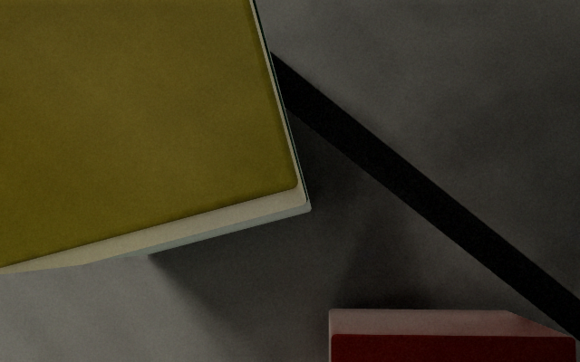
> Distance between the surface at (546, 32) and the surface at (242, 197) please
[A] 13.5 centimetres [B] 6.2 centimetres
[A] 13.5 centimetres
> what's the real distance the surface at (495, 14) to the surface at (227, 52)
[A] 12.4 centimetres [B] 18.4 centimetres [C] 40.3 centimetres [D] 27.2 centimetres
[A] 12.4 centimetres
> Estimate the camera's range to the surface at (495, 14).
[A] 18.9 centimetres [B] 8.9 centimetres
[A] 18.9 centimetres
> What's the z-distance of the surface at (261, 277) from the camera?
[A] 28.9 centimetres [B] 44.7 centimetres [C] 18.6 centimetres
[C] 18.6 centimetres
> What's the camera's distance to the surface at (254, 32)?
[A] 5.5 centimetres [B] 14.8 centimetres [C] 9.0 centimetres
[C] 9.0 centimetres
> Under 4 centimetres from the camera, the surface at (227, 52)?
[A] Yes [B] No
[B] No
